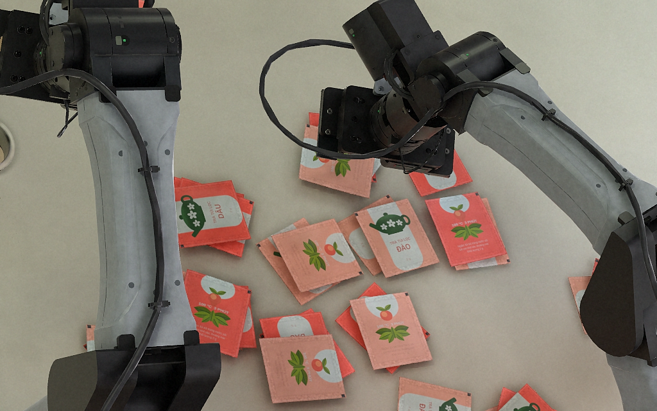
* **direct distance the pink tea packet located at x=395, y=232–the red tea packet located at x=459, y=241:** 0.2 feet.
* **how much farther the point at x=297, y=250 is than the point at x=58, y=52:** 2.0 feet.
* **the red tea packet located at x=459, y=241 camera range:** 7.5 feet.
